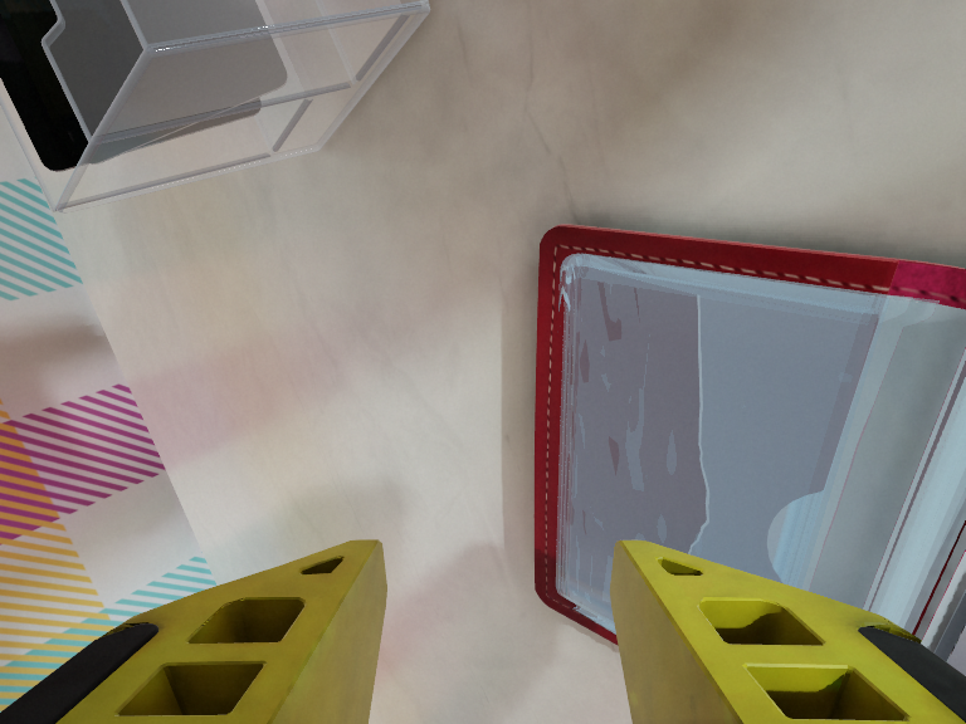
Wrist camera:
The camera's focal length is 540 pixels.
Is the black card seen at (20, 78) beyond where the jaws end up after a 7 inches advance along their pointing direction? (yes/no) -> no
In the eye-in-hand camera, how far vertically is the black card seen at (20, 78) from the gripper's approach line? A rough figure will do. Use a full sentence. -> The vertical component of the black card seen at (20, 78)'s offset from the gripper axis, in the wrist image, is 3 inches up.
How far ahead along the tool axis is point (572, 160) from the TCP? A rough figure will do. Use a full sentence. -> Looking down the gripper's axis, the fingertips are behind point (572, 160) by 2 inches.
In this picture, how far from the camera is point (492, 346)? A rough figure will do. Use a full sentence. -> Seen from the camera, point (492, 346) lies at a depth of 6 inches.
